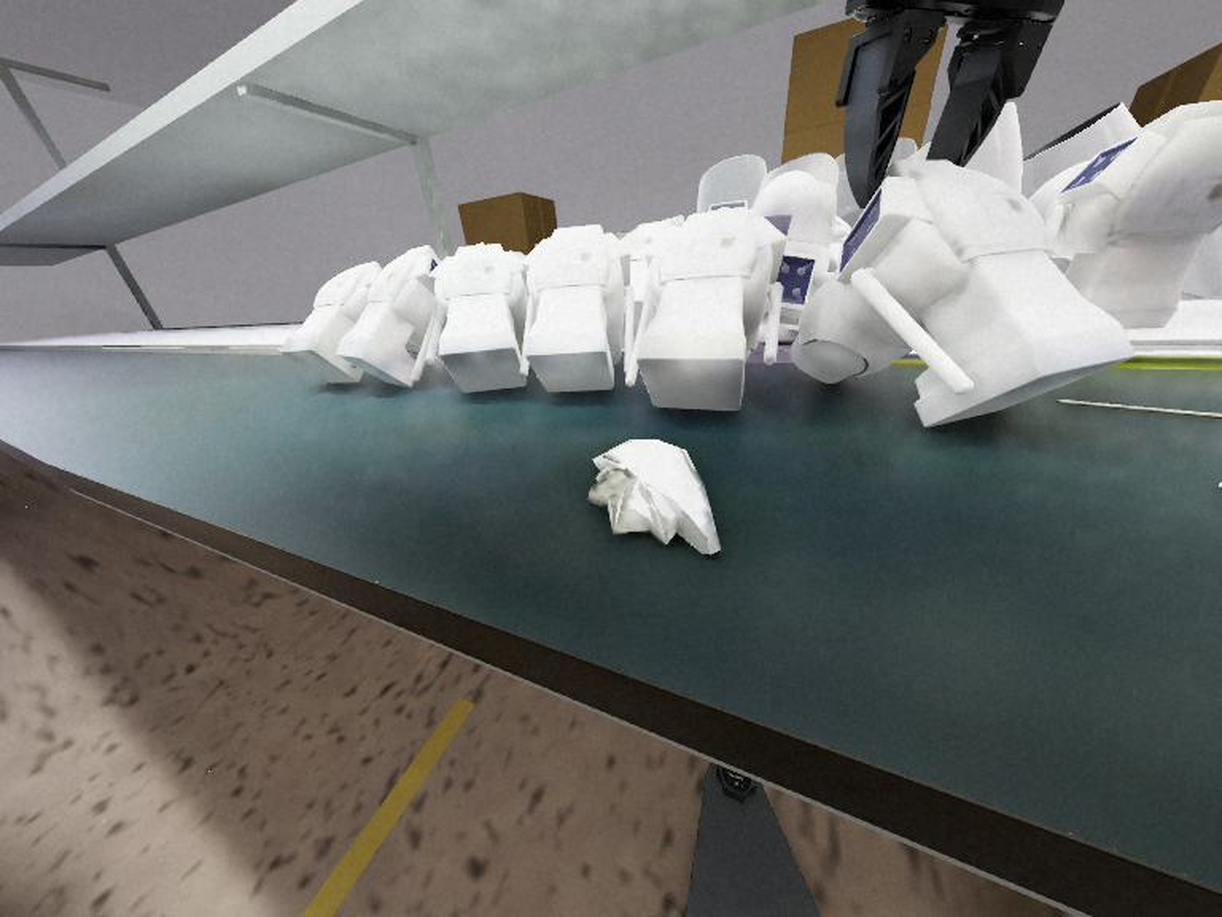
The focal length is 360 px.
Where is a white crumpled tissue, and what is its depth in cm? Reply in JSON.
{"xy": [634, 481], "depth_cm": 18.8}
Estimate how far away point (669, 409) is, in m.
0.322
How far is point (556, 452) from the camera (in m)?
0.260
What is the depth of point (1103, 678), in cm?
10.0
